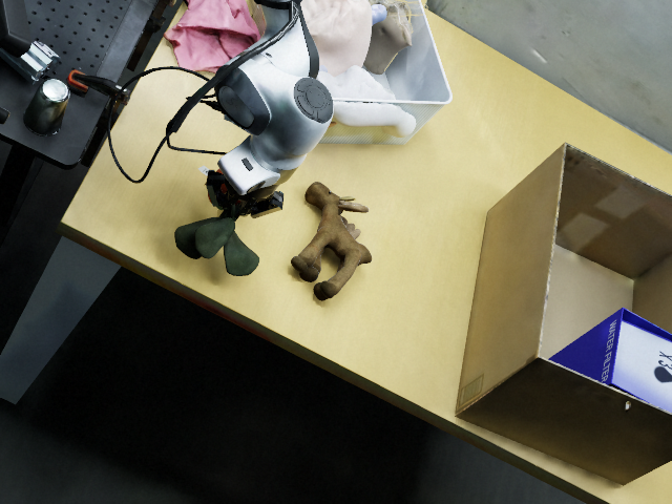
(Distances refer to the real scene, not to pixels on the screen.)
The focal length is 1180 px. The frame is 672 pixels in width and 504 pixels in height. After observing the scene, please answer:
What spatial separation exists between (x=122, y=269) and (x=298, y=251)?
31.88 inches

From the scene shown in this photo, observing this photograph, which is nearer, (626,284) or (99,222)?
(99,222)

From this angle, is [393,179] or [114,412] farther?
[114,412]

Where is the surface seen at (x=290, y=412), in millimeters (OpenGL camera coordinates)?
(-108, -378, -2793)

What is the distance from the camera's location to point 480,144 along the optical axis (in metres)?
2.425

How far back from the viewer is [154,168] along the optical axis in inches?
80.59

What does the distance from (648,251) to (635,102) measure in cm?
41.8

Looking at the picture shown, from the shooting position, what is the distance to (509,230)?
2.193m

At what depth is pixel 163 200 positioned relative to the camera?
6.640 feet

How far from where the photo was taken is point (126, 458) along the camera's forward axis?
2.564 m

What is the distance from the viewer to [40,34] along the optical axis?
2059 mm

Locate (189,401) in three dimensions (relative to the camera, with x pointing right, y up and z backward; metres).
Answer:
(-0.333, -0.341, -2.693)

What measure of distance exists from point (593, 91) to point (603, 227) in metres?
0.431

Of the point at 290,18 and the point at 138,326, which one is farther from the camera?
the point at 138,326

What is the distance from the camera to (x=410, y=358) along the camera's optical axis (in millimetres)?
2092

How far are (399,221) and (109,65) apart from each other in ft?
1.980

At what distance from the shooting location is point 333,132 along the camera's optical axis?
2.208 meters

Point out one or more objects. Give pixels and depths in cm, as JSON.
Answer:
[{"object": "metal cup", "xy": [53, 89], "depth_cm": 191.8}, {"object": "brown moose", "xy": [342, 237], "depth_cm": 207.6}]
